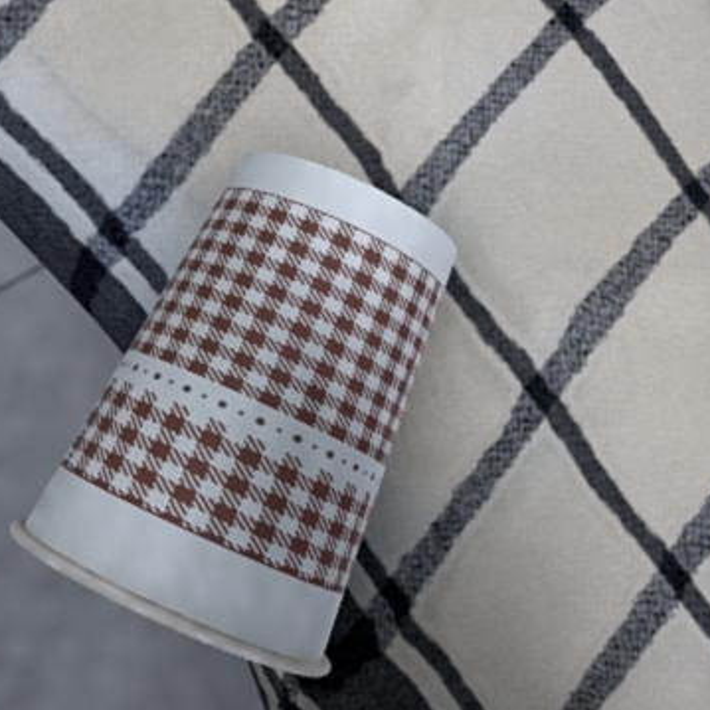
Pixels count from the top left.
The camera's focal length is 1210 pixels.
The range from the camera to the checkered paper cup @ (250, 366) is 23.2 cm.
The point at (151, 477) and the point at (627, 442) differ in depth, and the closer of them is the point at (151, 477).
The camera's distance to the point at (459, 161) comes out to 29.3 cm.
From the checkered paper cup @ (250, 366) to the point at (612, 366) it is 10.1 cm.
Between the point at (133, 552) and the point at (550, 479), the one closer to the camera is the point at (133, 552).
